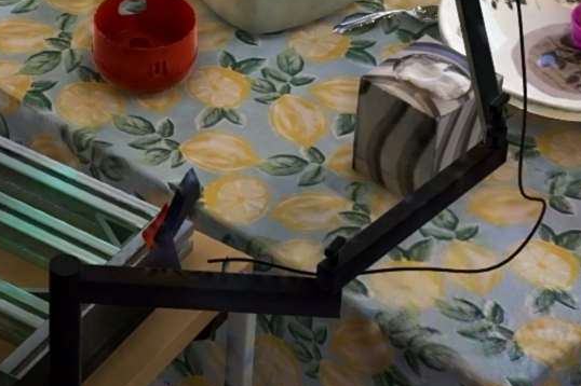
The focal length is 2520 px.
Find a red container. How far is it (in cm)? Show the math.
Position in the image: (162, 33)
Endpoints: (92, 40), (196, 40)
Size in the image = 196 − 92 = 104 px
Real size ≈ 11.9 cm
Distance from the camera = focal length × real size ÷ size in the image = 2520 × 11.9 ÷ 104 = 288.3 cm
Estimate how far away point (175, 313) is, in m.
2.525
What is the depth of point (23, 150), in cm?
267.0
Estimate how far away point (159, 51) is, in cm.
287.2
